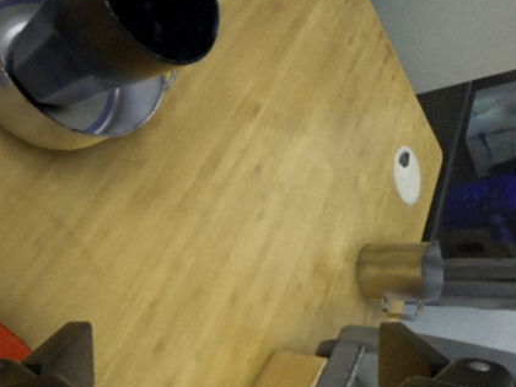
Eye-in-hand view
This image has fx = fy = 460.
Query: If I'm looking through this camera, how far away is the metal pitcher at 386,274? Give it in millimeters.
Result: 561 mm
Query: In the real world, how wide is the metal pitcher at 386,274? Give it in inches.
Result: 4.2 in
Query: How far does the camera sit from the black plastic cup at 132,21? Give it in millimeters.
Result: 292 mm
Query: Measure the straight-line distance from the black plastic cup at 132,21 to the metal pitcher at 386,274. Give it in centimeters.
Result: 41.1 cm
